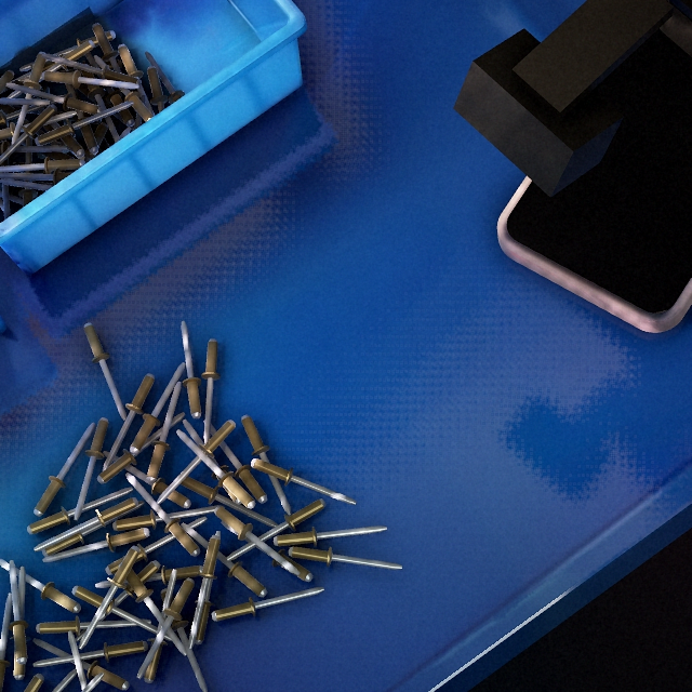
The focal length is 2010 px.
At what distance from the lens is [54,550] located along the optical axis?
2.444 ft

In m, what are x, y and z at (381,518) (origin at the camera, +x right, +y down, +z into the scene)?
(0.013, 0.064, 0.741)

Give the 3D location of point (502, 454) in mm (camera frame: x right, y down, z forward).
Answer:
(58, 40, 745)

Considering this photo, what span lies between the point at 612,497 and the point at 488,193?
132mm

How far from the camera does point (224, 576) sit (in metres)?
0.740

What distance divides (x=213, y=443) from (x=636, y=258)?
0.568ft

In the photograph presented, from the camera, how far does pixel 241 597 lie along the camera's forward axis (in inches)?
29.01

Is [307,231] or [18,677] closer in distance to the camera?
[18,677]

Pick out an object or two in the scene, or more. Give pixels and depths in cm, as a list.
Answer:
- loose rivet (277, 471): 74.4 cm

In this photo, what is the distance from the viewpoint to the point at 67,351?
2.559 ft

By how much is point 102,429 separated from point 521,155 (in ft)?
0.757

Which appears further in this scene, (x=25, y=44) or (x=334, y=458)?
(x=25, y=44)

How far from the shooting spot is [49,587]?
0.740 m

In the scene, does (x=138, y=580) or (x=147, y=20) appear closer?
(x=138, y=580)

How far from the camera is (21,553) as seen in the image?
75.3 cm

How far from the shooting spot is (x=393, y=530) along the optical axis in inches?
29.10

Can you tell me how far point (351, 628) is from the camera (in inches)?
28.65
